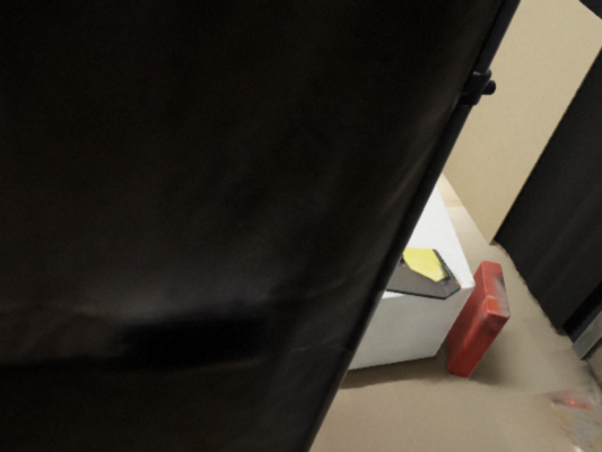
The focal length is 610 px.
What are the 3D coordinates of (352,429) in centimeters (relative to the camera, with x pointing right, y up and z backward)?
(13.2, -52.1, -156.8)

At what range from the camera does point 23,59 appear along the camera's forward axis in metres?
0.40

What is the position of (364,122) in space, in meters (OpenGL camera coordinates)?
(0.052, 0.085, -0.504)

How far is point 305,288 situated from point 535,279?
5.110ft

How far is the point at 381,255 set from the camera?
68.0cm

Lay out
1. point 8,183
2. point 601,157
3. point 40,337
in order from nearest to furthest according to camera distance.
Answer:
1. point 8,183
2. point 40,337
3. point 601,157

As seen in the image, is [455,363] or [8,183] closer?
[8,183]

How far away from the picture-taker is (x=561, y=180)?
1.86m

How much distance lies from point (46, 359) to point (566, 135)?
64.64 inches

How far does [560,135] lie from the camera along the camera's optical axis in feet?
6.00

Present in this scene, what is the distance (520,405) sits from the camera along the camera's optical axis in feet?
5.63

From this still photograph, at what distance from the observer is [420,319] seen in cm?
160.3

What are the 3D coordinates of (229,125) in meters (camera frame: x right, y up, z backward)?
(-0.056, 0.078, -0.480)

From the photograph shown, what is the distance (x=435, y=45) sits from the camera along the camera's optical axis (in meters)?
0.48

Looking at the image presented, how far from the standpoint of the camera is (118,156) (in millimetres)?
471

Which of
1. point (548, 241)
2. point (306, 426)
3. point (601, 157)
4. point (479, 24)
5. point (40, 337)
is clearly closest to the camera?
point (479, 24)

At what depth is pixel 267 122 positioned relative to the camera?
19.14 inches

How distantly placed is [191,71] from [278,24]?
71 mm

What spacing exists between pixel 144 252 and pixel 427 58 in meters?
0.29

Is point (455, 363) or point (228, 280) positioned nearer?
point (228, 280)

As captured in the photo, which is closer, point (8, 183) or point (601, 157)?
point (8, 183)

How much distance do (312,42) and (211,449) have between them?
632 millimetres

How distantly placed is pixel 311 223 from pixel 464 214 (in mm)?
1807
